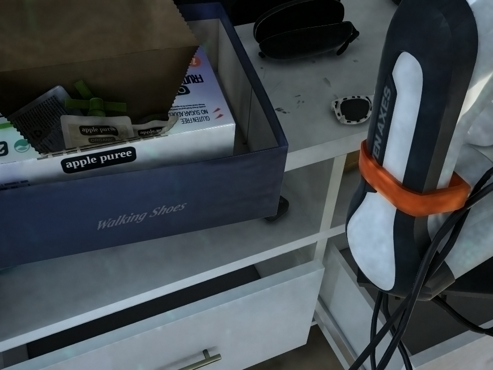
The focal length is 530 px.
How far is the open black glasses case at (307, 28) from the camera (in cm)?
84.3
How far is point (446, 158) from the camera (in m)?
0.319
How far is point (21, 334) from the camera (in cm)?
69.9
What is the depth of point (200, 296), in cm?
106.8
